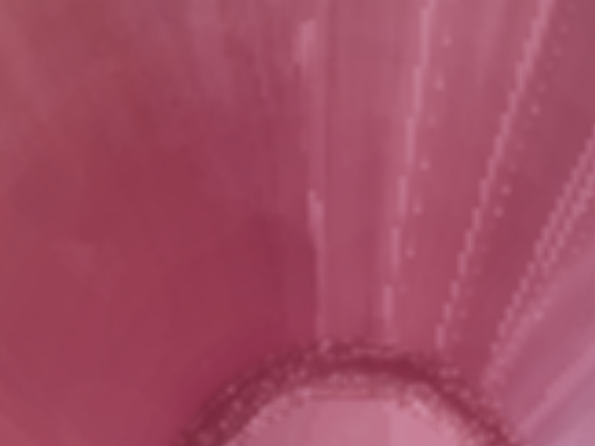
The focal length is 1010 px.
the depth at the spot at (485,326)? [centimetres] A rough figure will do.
Looks like 13 cm.

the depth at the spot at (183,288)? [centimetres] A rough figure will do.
Looks like 12 cm.

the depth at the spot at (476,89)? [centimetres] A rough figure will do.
Looks like 10 cm.

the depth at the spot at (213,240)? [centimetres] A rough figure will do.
Looks like 12 cm.

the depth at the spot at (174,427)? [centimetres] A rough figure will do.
Looks like 14 cm.

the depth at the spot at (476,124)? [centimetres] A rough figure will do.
Looks like 11 cm.

